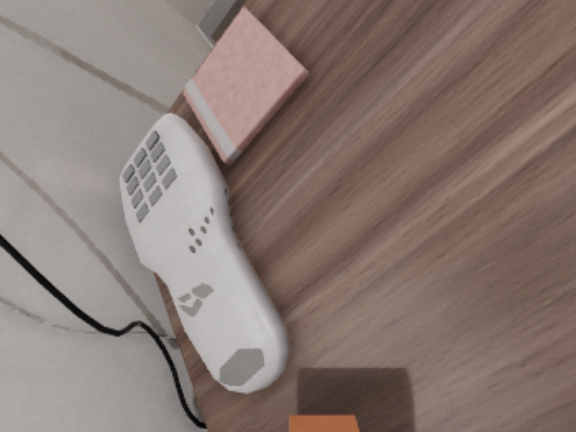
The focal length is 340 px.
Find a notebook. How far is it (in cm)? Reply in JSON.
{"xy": [268, 81], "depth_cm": 20.6}
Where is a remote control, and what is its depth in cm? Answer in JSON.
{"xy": [196, 199], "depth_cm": 20.8}
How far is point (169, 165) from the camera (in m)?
0.229
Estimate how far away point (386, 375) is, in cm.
14.6
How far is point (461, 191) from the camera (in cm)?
14.0
